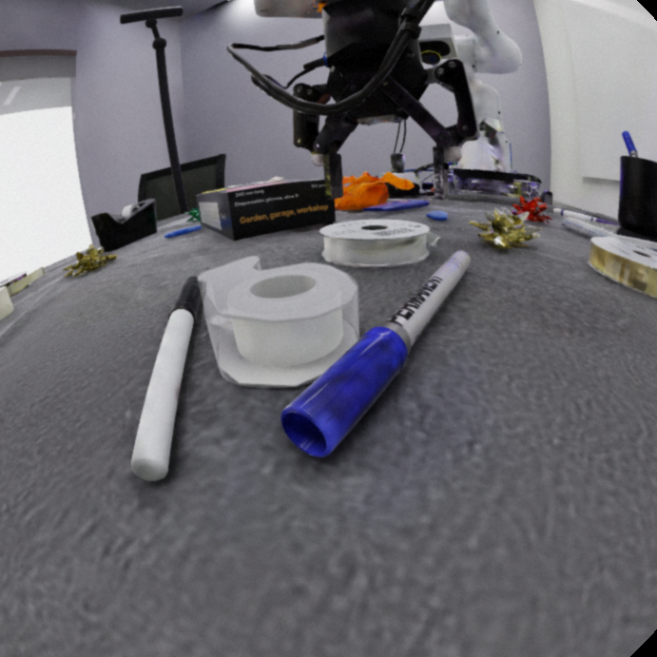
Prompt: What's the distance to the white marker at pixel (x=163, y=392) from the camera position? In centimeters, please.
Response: 8

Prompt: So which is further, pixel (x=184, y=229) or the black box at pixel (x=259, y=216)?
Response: pixel (x=184, y=229)

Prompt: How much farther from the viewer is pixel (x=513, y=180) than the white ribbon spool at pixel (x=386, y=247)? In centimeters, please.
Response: 44

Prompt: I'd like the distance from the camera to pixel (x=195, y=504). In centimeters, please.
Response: 6

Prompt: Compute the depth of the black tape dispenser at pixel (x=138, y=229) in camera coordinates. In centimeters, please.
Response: 46

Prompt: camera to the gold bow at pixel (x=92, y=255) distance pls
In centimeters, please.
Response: 30

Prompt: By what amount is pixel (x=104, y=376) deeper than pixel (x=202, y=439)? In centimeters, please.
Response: 3

